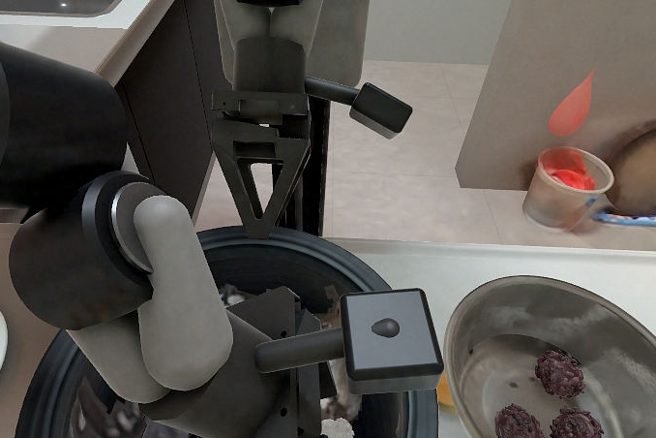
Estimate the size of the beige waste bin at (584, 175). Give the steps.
Real size ≈ 30.9 cm
Edge pixels: (528, 219), (590, 154)
Size in the image = √((590 - 528)² + (219 - 154)²) = 90 px
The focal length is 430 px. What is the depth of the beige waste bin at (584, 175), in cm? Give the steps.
Distance = focal length · real size / size in the image = 430 · 30.9 / 90 = 147.6 cm
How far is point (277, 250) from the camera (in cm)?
32.9
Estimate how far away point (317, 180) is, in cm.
78.4
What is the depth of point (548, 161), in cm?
157.4
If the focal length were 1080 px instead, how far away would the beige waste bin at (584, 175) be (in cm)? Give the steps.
Distance = focal length · real size / size in the image = 1080 · 30.9 / 90 = 370.8 cm
